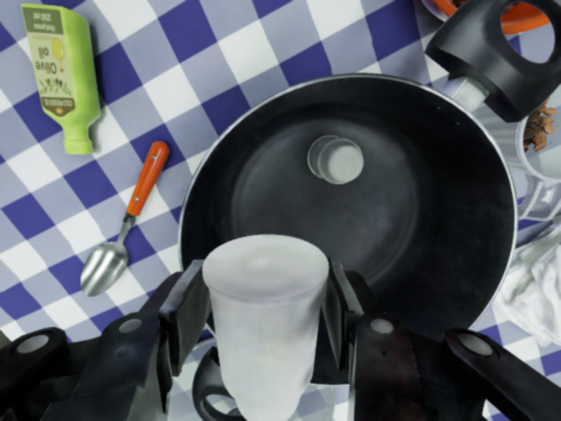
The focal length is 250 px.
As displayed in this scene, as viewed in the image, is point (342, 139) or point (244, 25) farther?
point (244, 25)

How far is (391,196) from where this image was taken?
0.276m

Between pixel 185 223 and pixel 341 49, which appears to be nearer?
pixel 185 223

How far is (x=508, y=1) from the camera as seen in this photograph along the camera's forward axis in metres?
0.135

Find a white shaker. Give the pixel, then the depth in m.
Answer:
(256,331), 0.076 m

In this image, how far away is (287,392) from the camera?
0.289 feet

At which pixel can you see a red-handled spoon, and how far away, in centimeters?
(110,263), 29.4 centimeters

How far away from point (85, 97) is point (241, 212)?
179 millimetres

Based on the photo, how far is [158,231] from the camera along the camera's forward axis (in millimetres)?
289

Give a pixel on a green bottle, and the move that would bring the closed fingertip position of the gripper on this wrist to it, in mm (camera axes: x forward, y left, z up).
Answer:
(64, 84), offset (109, 185, 138)

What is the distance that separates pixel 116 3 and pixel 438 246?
1.274ft

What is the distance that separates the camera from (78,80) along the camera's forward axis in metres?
0.219

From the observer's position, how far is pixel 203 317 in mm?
91

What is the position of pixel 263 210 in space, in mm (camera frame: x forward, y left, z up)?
(279, 19, 0)

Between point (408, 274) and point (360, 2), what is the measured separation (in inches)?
10.98

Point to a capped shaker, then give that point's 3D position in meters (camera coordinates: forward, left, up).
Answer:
[329,151], at (0.200, -0.039, 0.048)

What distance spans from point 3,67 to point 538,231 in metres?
0.598

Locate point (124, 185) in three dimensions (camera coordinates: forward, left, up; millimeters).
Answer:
(273, 172, 28)

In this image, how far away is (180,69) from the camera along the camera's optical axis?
242 millimetres

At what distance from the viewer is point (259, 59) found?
0.240 m

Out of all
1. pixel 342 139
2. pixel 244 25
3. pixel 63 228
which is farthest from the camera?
pixel 63 228
